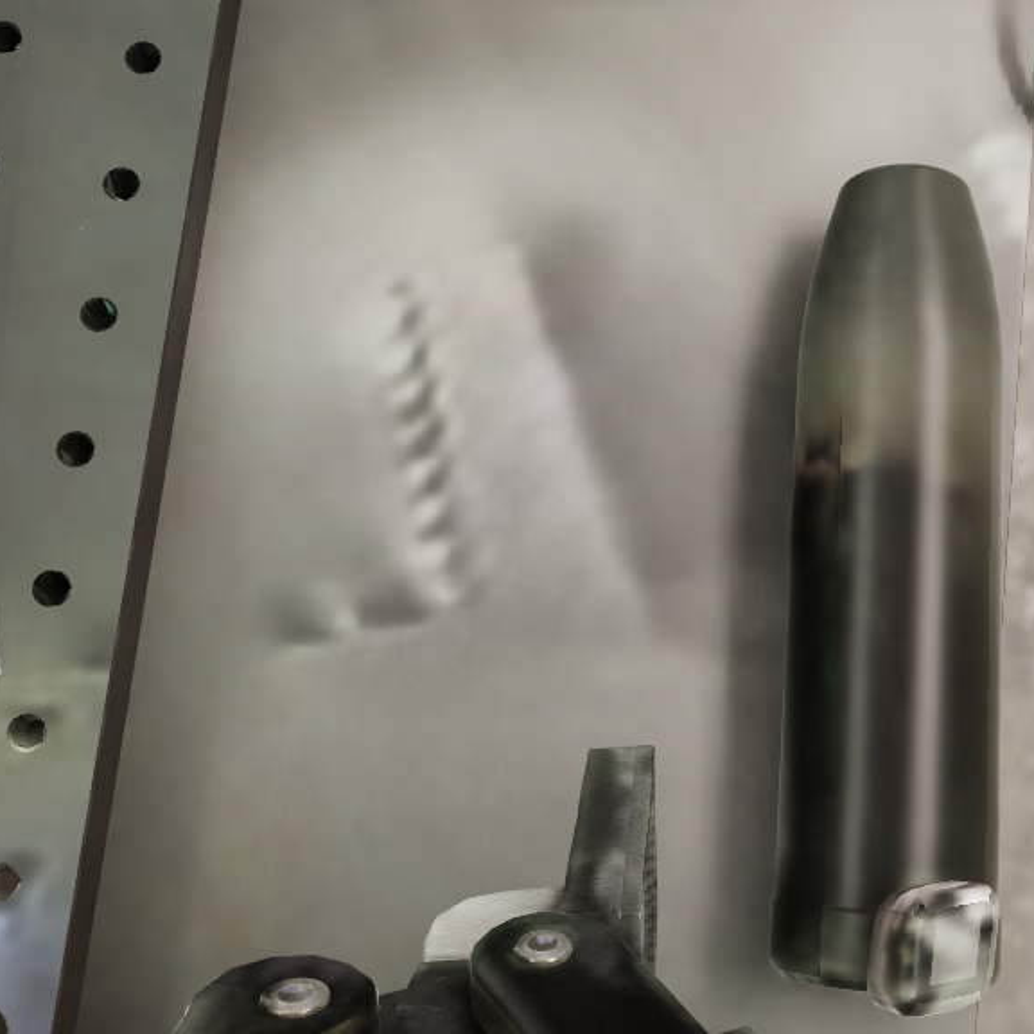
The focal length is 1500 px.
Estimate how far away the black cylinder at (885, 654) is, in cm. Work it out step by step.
Real size: about 15.0 cm
Endpoints: (884, 1008), (888, 165)
Size in the image = sqrt((888 - 884)^2 + (1008 - 165)^2) = 843 px
Distance from the camera = focal length * real size / size in the image = 1500 * 15.0 / 843 = 26.7 cm
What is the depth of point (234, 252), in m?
0.295
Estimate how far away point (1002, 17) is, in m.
0.325
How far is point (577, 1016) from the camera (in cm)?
10.9
